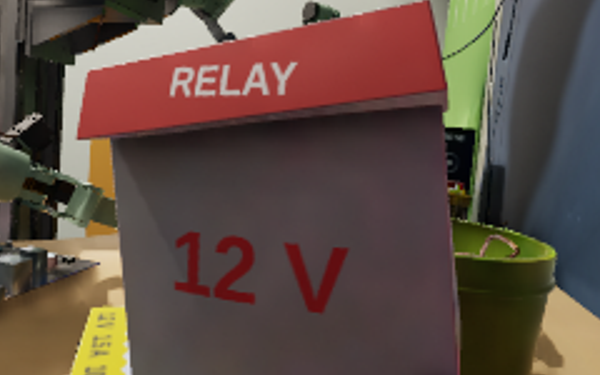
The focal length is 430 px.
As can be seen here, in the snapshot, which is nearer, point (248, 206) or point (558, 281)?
point (248, 206)

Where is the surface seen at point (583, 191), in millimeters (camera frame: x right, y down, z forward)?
(420, 3, 672)

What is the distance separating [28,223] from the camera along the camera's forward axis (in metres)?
1.069

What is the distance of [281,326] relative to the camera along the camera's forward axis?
142 mm

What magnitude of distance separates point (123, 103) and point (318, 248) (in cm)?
8.0

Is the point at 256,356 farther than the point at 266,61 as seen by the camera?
Yes

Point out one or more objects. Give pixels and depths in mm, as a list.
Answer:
- small carton [311, 73]: 117 mm

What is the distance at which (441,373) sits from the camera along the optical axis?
0.132 meters

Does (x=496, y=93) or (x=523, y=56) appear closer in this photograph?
(x=523, y=56)

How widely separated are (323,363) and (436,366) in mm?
34

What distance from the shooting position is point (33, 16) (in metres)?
0.920

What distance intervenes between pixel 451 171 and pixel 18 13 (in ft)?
3.545

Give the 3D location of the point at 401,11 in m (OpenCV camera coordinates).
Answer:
(0.026, -0.046, 0.111)

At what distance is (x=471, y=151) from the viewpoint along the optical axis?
3.388 feet

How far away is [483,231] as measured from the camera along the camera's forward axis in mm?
321

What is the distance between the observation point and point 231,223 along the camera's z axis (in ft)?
0.473

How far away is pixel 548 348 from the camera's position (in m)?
0.388
